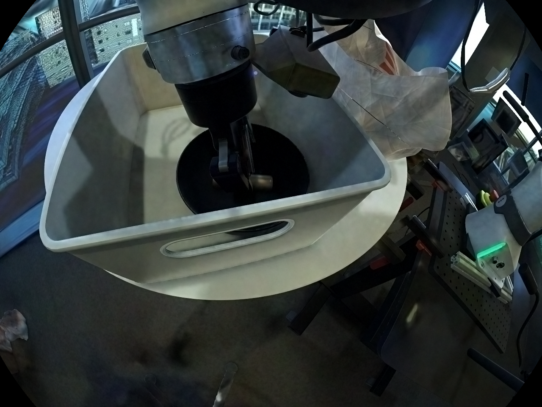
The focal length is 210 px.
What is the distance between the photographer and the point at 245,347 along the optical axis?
31.63 inches

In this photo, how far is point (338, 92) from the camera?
0.32 m

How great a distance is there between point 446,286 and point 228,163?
17.38 inches

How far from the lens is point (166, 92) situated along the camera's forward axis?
1.207 ft

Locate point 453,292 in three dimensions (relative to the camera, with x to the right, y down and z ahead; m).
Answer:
(0.360, 0.175, 0.288)

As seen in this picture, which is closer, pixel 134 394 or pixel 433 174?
pixel 433 174

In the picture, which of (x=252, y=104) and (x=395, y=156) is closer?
(x=252, y=104)

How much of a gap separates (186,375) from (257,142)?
0.98 meters

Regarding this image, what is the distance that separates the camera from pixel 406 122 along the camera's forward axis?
24.1 centimetres

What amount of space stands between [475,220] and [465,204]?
0.367 ft

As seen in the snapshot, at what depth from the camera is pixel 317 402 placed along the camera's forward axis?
0.69m

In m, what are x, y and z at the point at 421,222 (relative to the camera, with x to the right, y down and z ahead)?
(0.275, 0.035, 0.325)

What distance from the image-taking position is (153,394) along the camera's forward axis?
0.53 meters

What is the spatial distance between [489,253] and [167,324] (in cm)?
115.1

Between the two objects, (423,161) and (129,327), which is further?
(129,327)

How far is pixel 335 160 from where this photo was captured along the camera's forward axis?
239 millimetres

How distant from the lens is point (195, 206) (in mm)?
270

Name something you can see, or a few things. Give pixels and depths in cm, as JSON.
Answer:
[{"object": "small torch", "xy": [257, 182], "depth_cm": 30.8}]
